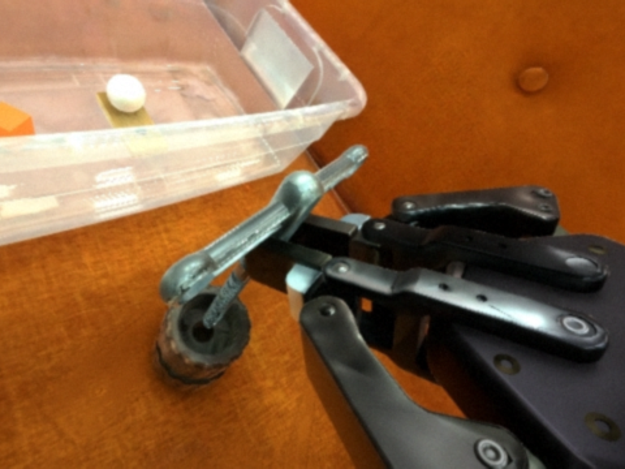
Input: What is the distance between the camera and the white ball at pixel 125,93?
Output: about 30.9 cm
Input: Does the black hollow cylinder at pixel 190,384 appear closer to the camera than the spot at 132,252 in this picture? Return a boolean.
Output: true
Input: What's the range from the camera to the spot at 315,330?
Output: about 8.7 cm
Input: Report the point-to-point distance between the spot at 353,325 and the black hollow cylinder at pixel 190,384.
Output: about 18.3 cm
